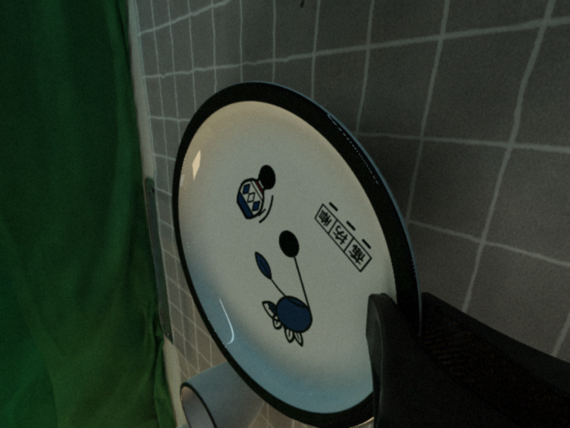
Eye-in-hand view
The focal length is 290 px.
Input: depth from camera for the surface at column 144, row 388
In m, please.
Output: 0.564 metres
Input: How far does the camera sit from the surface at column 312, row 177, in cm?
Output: 14.0 centimetres
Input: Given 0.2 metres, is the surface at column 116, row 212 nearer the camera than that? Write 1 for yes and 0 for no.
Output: 0
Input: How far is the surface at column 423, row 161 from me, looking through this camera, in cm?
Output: 15.7 centimetres
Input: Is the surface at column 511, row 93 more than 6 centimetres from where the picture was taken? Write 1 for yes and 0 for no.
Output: 1
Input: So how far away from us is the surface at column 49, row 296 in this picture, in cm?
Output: 40.0 centimetres
